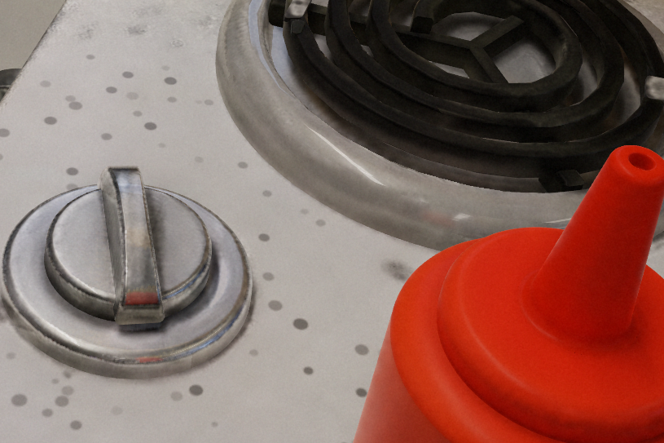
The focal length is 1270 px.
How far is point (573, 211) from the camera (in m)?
0.294
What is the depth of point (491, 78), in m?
0.327
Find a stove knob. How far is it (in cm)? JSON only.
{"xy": [151, 241], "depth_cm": 25.4}
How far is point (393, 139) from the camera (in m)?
0.301
